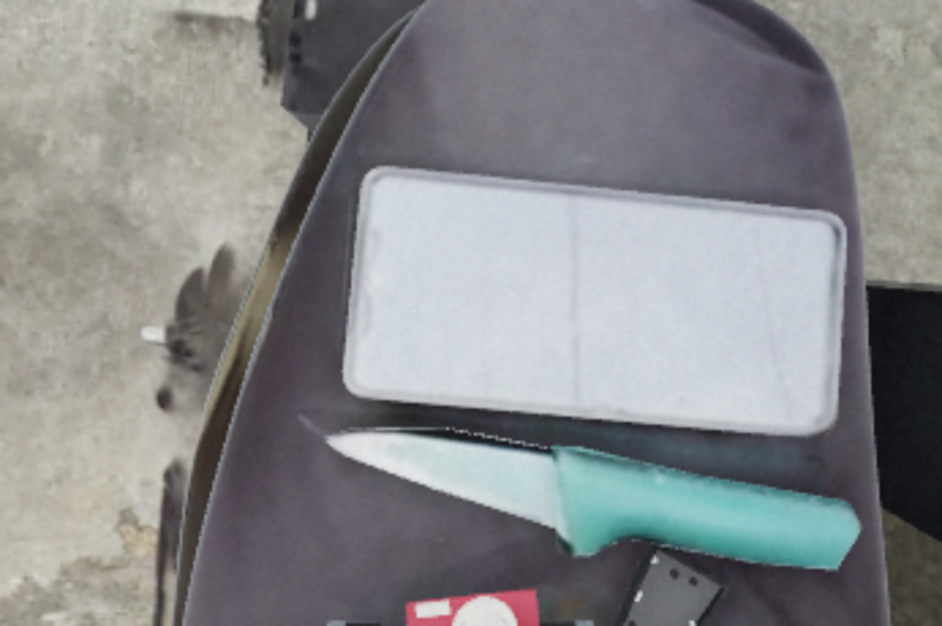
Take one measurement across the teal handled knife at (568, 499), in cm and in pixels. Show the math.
Physical size ≈ 16.7 cm
Edges: (345, 455), (843, 555)
Apparent size = √((843 − 345)² + (555 − 455)²) = 508 px
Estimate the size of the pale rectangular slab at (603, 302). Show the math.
Physical size ≈ 16.5 cm
Edges: (351, 280), (840, 324)
Apparent size = √((840 − 351)² + (324 − 280)²) = 491 px
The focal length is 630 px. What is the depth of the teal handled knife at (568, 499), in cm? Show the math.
Distance from the camera = focal length × physical size / apparent size = 630 × 16.7 / 508 = 20.7 cm
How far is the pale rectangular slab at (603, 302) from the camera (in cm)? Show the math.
Distance from the camera = focal length × physical size / apparent size = 630 × 16.5 / 491 = 21.2 cm
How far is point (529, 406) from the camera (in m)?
0.208
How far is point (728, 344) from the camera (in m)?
0.212
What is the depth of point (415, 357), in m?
0.207
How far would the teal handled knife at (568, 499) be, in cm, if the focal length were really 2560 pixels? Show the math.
Distance from the camera = focal length × physical size / apparent size = 2560 × 16.7 / 508 = 84.2 cm
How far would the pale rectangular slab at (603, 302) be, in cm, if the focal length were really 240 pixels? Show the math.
Distance from the camera = focal length × physical size / apparent size = 240 × 16.5 / 491 = 8.1 cm
